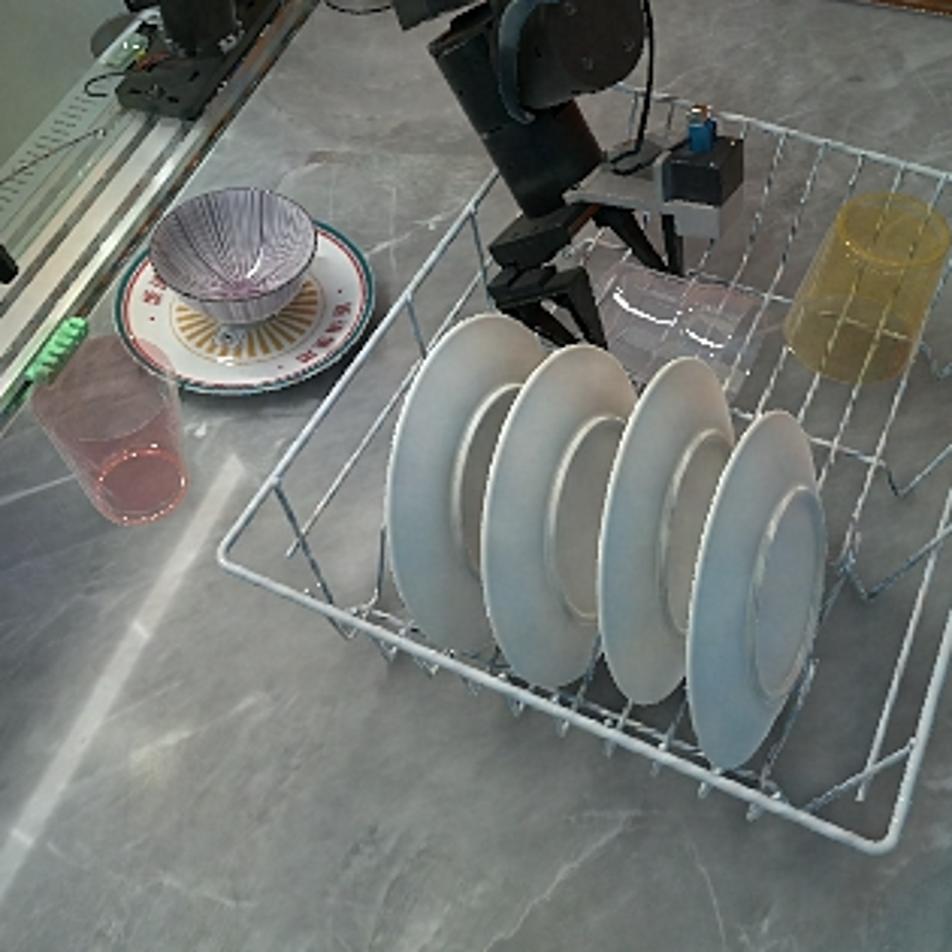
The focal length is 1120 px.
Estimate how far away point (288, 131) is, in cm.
90.6
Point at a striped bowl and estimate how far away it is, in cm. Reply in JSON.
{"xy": [228, 282], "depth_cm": 77.8}
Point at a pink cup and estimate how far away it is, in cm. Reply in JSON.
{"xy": [140, 476], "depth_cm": 64.2}
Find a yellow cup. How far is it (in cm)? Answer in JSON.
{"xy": [871, 285], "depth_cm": 65.2}
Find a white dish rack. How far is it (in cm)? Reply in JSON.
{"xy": [847, 838], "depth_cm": 45.5}
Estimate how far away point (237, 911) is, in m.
0.556
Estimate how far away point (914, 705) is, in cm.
61.6
